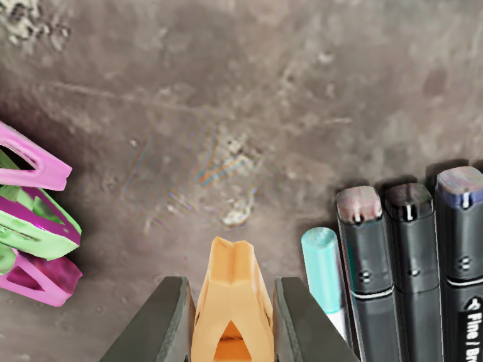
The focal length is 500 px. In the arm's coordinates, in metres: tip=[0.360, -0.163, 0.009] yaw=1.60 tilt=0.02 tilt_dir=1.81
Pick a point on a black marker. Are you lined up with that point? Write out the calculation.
Black marker: at (366, 247)
Where the gripper would land: (231, 148)
Gap right in the picture ≈ 0.043 m
Gap up in the picture ≈ -0.028 m
Picture right, in the arm's axes = (cos(yaw), sin(yaw)) = (cos(1.60), sin(1.60)) = (-0.029, 1.000)
Picture up, in the arm's axes = (-sin(yaw), cos(yaw)) = (-1.000, -0.029)
Move = gap right · picture right + gap up · picture up = 0.043 · (-0.029, 1.000) + (-0.028) · (-1.000, -0.029) = (0.027, 0.044) m
Goal = tip + move = (0.360, -0.163) + (0.027, 0.044) = (0.387, -0.119) m
Distance to move = √(0.027² + 0.044²) = 0.052 m
Lined up (within 0.02 m)? 0.052 ≥ 0.02, so no
